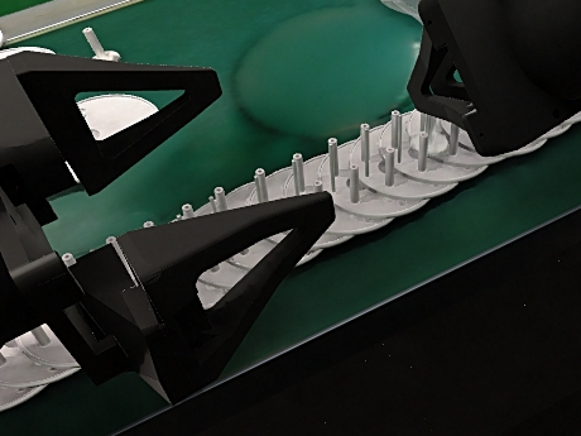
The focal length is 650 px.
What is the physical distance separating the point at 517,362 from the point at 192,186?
821 mm

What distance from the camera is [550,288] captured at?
3.636ft

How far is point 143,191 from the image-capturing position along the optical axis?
40.2cm

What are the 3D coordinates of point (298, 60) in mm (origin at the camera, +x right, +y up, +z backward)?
(10, 108, -453)

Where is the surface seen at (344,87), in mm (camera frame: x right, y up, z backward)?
(38, 84, -423)

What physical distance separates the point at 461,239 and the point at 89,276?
0.560 feet

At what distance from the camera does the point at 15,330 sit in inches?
9.82

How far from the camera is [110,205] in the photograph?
401 millimetres

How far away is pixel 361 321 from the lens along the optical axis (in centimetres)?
31.2

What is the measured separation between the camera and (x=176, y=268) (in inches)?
8.03

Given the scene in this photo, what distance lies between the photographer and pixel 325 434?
3.464 ft

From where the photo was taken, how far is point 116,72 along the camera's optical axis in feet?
0.967

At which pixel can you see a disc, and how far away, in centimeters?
(412,169), 34.6 centimeters

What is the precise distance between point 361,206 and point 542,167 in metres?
0.103

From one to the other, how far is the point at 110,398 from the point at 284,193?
12.7 centimetres
